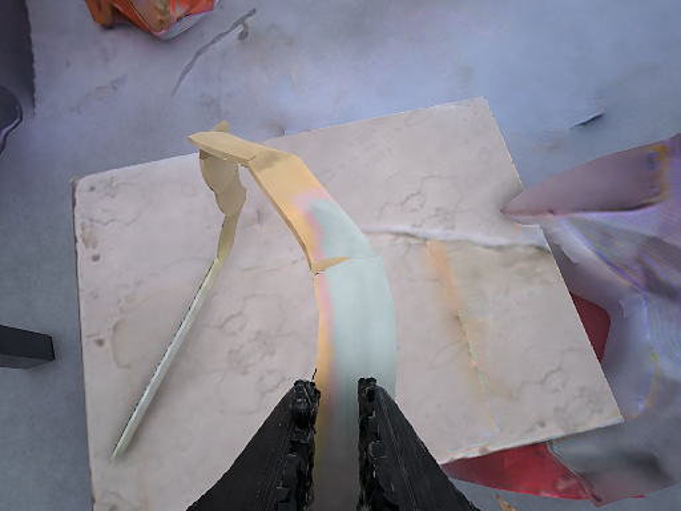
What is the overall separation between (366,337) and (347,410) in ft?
0.04

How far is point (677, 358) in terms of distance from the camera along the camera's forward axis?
37.8 centimetres

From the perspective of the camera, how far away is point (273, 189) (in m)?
0.12

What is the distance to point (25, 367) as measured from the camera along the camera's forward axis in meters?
0.77

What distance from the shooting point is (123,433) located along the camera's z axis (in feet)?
1.07

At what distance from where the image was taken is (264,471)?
60 mm

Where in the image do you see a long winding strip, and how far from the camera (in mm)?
(323, 228), 110 mm

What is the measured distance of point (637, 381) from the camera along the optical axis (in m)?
0.39

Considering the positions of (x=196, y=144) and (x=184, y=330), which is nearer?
(x=196, y=144)

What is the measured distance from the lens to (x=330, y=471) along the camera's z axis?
0.291ft

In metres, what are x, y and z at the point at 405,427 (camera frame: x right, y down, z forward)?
(0.009, 0.025, 0.073)

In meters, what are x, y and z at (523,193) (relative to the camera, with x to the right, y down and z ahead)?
(0.132, -0.045, 0.365)

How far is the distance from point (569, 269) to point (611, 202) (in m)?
0.07

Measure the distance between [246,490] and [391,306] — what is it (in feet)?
0.17

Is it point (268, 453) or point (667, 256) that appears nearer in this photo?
point (268, 453)

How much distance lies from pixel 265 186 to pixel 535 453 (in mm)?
344

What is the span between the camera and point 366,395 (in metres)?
0.08

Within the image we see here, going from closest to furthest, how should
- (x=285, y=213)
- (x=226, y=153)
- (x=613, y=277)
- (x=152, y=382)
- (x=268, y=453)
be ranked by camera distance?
(x=268, y=453), (x=285, y=213), (x=226, y=153), (x=152, y=382), (x=613, y=277)
